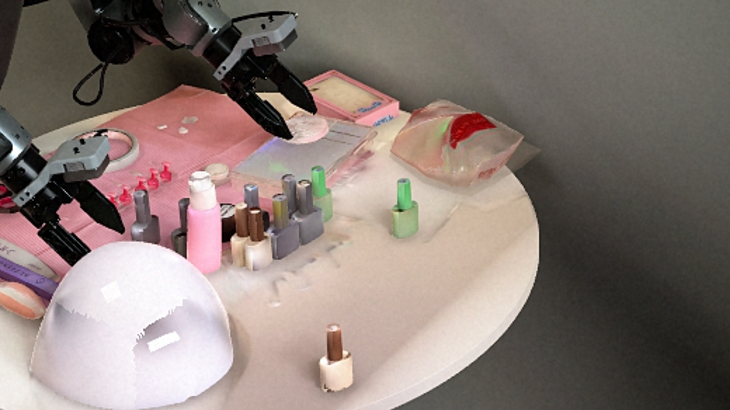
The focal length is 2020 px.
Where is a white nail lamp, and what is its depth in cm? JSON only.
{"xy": [115, 358], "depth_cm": 196.8}
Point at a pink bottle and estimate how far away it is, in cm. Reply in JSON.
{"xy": [207, 229], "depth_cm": 215.0}
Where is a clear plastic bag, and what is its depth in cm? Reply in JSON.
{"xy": [421, 148], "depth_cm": 233.1}
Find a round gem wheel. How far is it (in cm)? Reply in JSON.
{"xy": [296, 125], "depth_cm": 235.2}
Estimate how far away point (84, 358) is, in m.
1.981
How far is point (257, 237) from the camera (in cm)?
216.6
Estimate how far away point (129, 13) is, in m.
2.414
